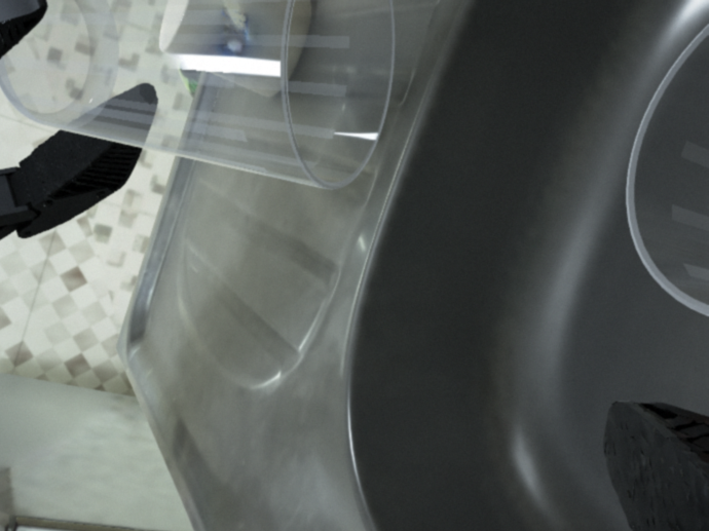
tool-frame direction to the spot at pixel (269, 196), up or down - Down
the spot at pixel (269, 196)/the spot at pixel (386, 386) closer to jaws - The spot at pixel (386, 386)
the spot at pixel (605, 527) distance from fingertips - 0.28 metres
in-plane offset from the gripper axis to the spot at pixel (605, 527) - Right: 0.14 metres, down: 0.18 metres
